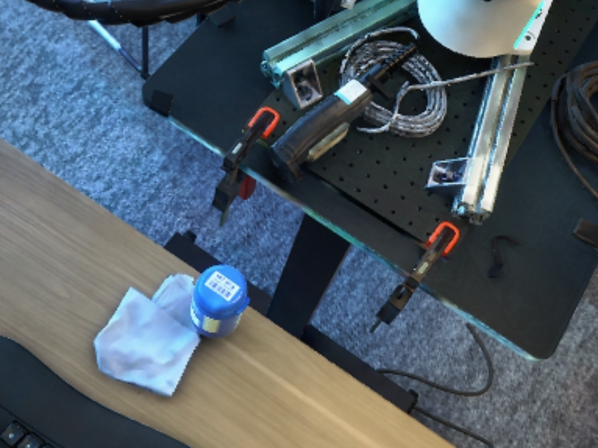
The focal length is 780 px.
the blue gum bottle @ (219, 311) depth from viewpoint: 78.9 cm.
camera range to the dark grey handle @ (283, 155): 92.8 cm.
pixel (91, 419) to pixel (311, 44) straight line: 54.2 cm.
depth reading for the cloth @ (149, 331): 85.7 cm.
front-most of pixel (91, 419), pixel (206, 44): Pixel (91, 419).
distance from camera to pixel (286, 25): 107.6 cm.
